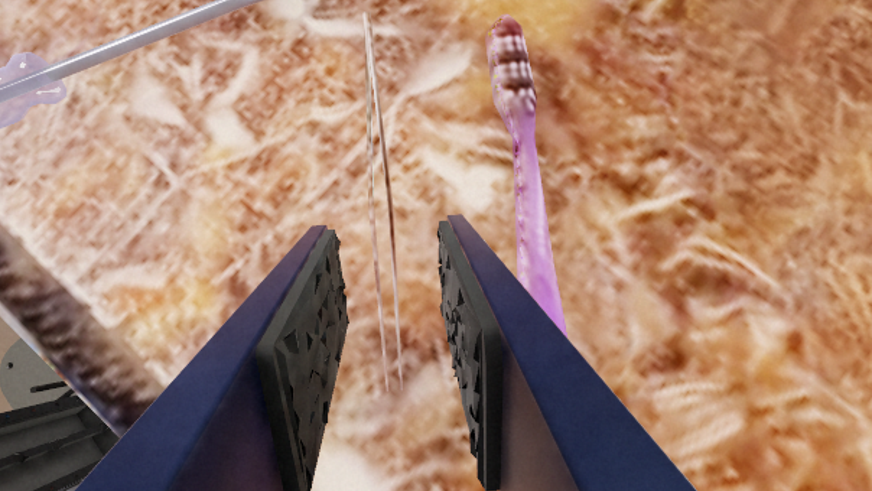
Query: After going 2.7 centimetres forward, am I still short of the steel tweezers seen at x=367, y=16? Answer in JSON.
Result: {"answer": true}
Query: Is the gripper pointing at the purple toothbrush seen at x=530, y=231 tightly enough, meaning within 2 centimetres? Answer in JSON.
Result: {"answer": false}
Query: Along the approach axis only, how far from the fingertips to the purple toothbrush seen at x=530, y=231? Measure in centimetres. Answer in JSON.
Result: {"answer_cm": 1.7}
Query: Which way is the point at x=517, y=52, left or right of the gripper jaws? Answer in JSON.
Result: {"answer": "right"}
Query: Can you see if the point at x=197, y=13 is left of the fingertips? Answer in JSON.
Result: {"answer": true}
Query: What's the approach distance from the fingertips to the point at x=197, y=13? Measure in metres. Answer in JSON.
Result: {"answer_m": 0.055}
